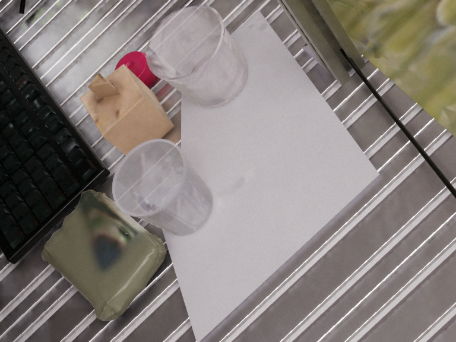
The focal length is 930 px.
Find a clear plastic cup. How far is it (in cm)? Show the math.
Pixel: (200, 56)
Edges: (162, 19), (237, 94)
Apparent size = √((237 - 162)² + (94 - 19)²) = 106 px
Actual size ≈ 10.2 cm
Depth = focal length · actual size / apparent size = 930 · 10.2 / 106 = 89.5 cm
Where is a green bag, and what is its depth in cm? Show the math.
Pixel: (120, 248)
Edges: (74, 286), (131, 217)
Apparent size = √((131 - 74)² + (286 - 217)²) = 89 px
Actual size ≈ 8.4 cm
Depth = focal length · actual size / apparent size = 930 · 8.4 / 89 = 87.8 cm
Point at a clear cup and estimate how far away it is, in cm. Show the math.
Pixel: (174, 209)
Edges: (118, 164), (212, 205)
Apparent size = √((212 - 118)² + (205 - 164)²) = 103 px
Actual size ≈ 9.4 cm
Depth = focal length · actual size / apparent size = 930 · 9.4 / 103 = 84.9 cm
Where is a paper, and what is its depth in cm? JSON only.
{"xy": [262, 200], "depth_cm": 84.8}
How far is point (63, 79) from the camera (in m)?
1.04
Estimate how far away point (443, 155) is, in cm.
78.6
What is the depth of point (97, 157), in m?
0.95
